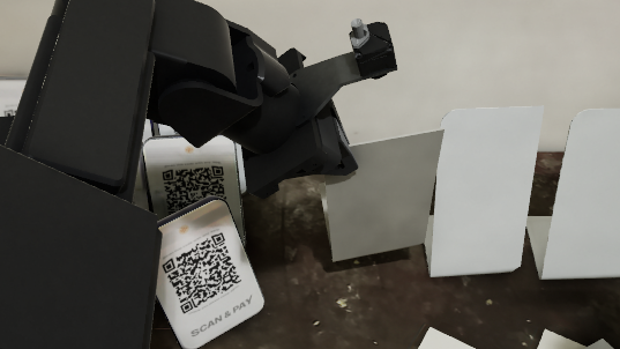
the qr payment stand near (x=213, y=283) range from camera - 62.1 centimeters
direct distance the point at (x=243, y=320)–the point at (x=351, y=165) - 25.1 centimeters
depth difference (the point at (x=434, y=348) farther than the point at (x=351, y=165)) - 13.7 centimeters
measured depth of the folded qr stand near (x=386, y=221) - 59.6 centimeters
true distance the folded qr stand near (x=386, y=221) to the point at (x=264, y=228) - 19.7 centimeters
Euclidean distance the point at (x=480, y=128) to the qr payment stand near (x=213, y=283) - 31.4 centimeters
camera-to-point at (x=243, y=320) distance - 65.3 centimeters
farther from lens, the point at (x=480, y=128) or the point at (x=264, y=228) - the point at (x=264, y=228)
